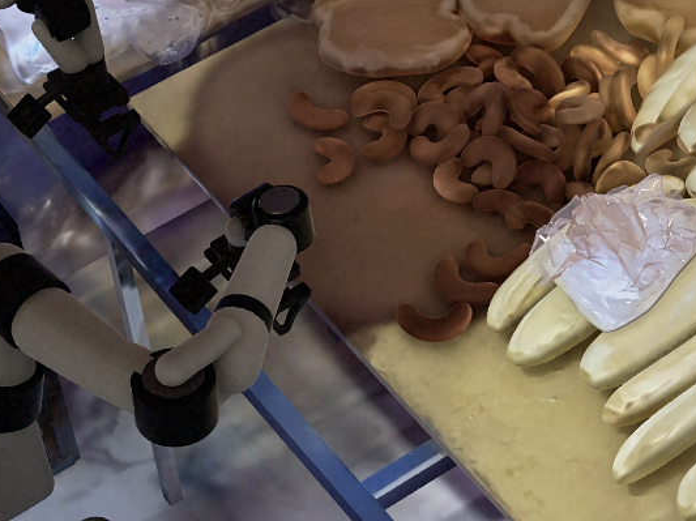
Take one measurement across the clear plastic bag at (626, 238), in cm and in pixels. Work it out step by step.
Actual span ≈ 14.9 cm
Opposite edges: (586, 194), (664, 280)
Apparent span = √((664 - 586)² + (280 - 194)²) = 116 px
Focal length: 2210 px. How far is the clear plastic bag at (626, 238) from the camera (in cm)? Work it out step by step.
Depth = focal length · actual span / apparent span = 2210 · 14.9 / 116 = 283.9 cm
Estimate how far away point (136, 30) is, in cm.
319.4
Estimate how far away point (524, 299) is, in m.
2.809
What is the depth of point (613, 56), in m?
3.113
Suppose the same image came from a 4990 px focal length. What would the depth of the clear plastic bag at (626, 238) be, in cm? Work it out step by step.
Depth = focal length · actual span / apparent span = 4990 · 14.9 / 116 = 641.0 cm
